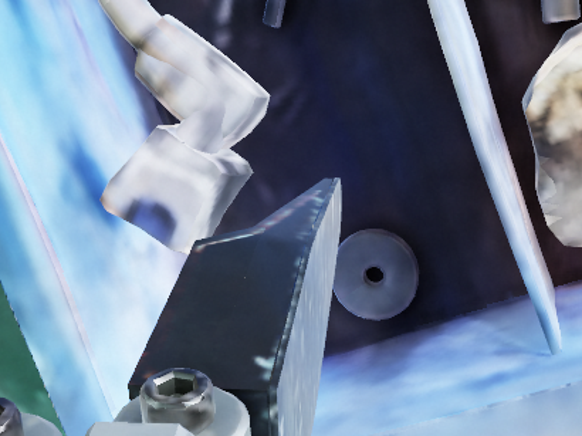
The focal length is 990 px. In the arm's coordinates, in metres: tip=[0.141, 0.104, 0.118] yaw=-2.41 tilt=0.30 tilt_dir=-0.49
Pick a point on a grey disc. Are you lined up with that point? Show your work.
Grey disc: at (396, 273)
Going straight down, the gripper lands at: (517, 124)
Offset right in the image: about -0.034 m
Offset up in the image: about -0.046 m
Image right, in the arm's axes = (cos(yaw), sin(yaw)) = (cos(-2.41), sin(-2.41)) = (-0.744, -0.668)
Image up, in the arm's axes = (-sin(yaw), cos(yaw)) = (0.668, -0.744)
Move = offset right * image right + offset up * image up = -0.034 * (-0.744, -0.668) + (-0.046) * (0.668, -0.744) = (-0.005, 0.057) m
New position = tip + move = (0.141, 0.104) + (-0.005, 0.057) = (0.136, 0.161) m
Distance to move = sqrt((-0.005)^2 + 0.057^2) = 0.057 m
Lined up (within 0.02 m)? 0.057 >= 0.02, so no
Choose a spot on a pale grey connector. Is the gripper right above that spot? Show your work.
Pale grey connector: at (207, 176)
Going straight down, the gripper lands at: (517, 124)
Offset right in the image: about -0.065 m
Offset up in the image: about -0.008 m
Image right, in the arm's axes = (cos(yaw), sin(yaw)) = (cos(-2.41), sin(-2.41)) = (-0.744, -0.668)
Image up, in the arm's axes = (-sin(yaw), cos(yaw)) = (0.668, -0.744)
Move = offset right * image right + offset up * image up = -0.065 * (-0.744, -0.668) + (-0.008) * (0.668, -0.744) = (0.043, 0.049) m
New position = tip + move = (0.141, 0.104) + (0.043, 0.049) = (0.184, 0.153) m
Distance to move = sqrt(0.043^2 + 0.049^2) = 0.065 m
Lined up (within 0.02 m)? 0.065 >= 0.02, so no
